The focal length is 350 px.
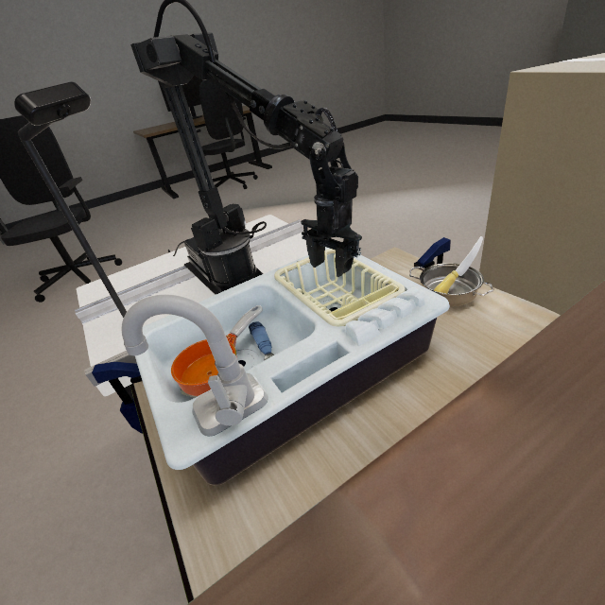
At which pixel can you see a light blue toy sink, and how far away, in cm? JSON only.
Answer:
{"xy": [314, 351], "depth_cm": 42.6}

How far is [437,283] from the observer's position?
0.643m

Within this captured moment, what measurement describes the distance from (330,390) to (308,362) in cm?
4.3

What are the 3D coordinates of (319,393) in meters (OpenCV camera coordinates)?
(0.019, 0.105, 0.399)

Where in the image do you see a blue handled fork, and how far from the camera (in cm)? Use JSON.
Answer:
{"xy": [265, 348], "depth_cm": 51.6}

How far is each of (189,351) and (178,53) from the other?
1.323 ft

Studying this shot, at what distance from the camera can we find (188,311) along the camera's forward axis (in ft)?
0.971

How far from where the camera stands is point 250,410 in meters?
0.362

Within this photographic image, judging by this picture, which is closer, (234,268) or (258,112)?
(258,112)

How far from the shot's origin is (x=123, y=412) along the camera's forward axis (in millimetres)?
585

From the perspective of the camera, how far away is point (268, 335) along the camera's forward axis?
1.844ft

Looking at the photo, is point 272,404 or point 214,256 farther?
point 214,256

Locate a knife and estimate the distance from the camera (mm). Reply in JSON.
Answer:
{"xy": [446, 284], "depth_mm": 585}

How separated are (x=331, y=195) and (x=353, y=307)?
15.6cm

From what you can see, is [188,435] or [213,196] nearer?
[188,435]

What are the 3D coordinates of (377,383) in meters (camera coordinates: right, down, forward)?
(0.100, 0.108, 0.462)

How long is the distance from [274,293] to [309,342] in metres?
0.155

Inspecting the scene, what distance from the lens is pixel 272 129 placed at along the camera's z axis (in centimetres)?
44.0

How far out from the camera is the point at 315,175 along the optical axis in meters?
0.432

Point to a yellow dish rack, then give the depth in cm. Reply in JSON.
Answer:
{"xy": [365, 305], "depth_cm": 47.4}

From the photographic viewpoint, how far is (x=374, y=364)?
0.434 meters
